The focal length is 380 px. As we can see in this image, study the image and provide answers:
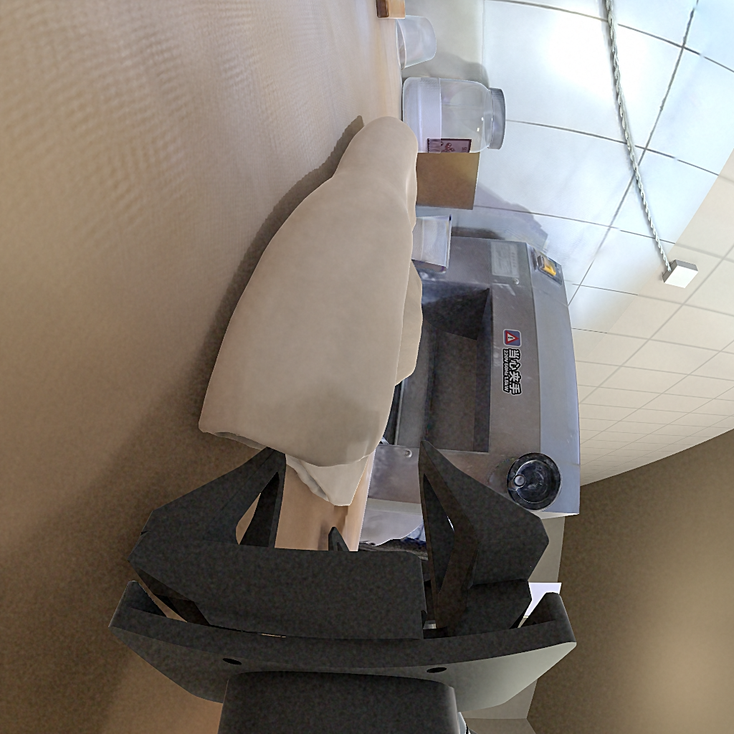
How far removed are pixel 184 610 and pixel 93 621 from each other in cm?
3.1

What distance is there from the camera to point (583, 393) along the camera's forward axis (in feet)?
5.621

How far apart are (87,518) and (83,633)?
3.8 cm

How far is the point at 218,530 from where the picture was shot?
8.7cm

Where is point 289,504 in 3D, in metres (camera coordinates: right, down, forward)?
(-0.053, 0.093, 0.241)

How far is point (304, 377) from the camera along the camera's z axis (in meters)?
0.122

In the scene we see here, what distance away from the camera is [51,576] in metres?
0.062

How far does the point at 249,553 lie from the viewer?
7.6cm

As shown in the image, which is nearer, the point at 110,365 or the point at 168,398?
the point at 110,365

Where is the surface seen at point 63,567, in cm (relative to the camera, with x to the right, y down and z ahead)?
(-8.1, 5.3, 6.7)

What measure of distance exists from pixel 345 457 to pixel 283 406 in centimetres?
3.4

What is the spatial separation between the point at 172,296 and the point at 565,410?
0.732 m

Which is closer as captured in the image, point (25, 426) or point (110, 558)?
point (25, 426)

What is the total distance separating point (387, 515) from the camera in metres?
1.169

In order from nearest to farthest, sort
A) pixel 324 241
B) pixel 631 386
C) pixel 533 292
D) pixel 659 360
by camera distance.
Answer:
1. pixel 324 241
2. pixel 533 292
3. pixel 659 360
4. pixel 631 386

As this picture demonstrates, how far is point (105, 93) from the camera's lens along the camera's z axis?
0.062 meters

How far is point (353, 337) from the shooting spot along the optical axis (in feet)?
0.459
